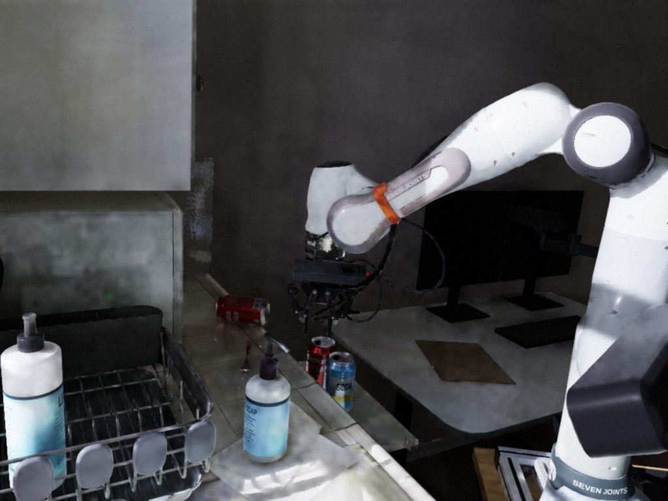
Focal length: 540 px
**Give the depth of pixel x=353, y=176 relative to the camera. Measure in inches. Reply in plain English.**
Pixel x=353, y=176 sits about 38.5 inches away.

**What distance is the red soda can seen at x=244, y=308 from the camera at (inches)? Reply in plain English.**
I'd estimate 51.2 inches.

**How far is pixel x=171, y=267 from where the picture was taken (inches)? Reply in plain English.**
42.7 inches.

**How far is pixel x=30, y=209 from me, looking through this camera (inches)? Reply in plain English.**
37.6 inches or so.

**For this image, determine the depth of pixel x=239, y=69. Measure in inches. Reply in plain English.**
Approximately 62.8 inches.

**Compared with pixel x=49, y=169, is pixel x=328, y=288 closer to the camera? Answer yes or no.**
no

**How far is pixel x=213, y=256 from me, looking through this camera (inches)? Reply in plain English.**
Somewhere near 67.0 inches.

